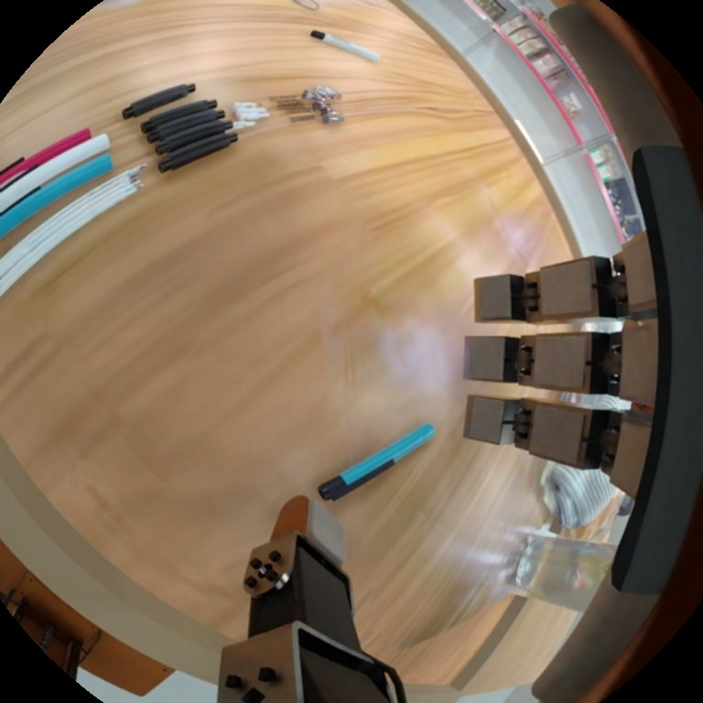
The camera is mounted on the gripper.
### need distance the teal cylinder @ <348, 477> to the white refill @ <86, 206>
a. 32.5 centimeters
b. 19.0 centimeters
b

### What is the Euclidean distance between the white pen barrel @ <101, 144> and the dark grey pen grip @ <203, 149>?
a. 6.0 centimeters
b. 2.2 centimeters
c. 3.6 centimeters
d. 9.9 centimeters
a

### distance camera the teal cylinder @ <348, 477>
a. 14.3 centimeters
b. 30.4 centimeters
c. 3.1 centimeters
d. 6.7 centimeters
a

